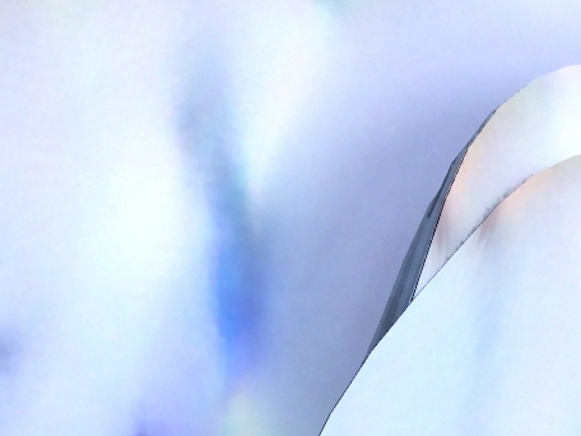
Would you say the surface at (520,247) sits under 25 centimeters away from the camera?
Yes.
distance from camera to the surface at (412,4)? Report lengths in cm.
24.5 centimeters.
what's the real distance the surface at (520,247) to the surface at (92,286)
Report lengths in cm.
10.5 centimeters.
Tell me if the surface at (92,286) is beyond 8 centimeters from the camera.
Yes.
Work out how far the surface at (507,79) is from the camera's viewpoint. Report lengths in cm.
25.2 centimeters.
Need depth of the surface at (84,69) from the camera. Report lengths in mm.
179 millimeters.
